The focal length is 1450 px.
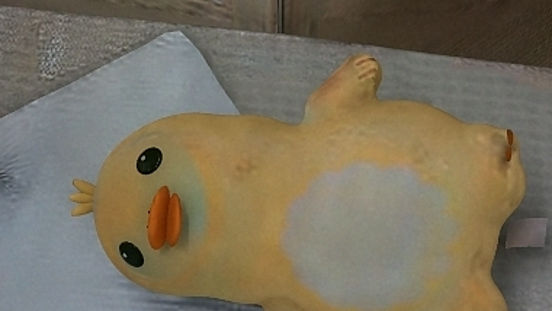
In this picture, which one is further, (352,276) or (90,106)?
(90,106)

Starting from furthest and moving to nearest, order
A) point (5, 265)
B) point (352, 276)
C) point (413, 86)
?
point (413, 86) → point (5, 265) → point (352, 276)

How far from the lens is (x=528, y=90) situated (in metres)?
0.80

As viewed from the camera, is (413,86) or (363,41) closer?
(413,86)

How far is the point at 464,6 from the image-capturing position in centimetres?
101.1

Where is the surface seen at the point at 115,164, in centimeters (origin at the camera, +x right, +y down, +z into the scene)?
(-7.6, 0.4, 69.1)

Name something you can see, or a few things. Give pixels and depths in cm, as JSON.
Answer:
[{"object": "yellow plush toy", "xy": [359, 259], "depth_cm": 65.9}]

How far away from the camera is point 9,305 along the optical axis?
0.74m

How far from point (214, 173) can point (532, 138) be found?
20.6 centimetres

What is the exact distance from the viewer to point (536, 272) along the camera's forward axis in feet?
2.47

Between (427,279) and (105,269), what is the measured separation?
0.589 ft

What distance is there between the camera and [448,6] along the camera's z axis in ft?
3.25

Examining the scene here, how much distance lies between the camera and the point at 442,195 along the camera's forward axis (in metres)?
0.66

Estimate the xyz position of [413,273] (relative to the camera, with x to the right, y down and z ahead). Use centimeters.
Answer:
(6.3, 5.4, 66.1)

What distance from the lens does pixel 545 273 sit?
0.75m

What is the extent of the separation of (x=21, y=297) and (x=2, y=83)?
0.417 ft

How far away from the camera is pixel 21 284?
746mm

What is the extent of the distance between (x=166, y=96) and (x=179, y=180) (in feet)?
0.44
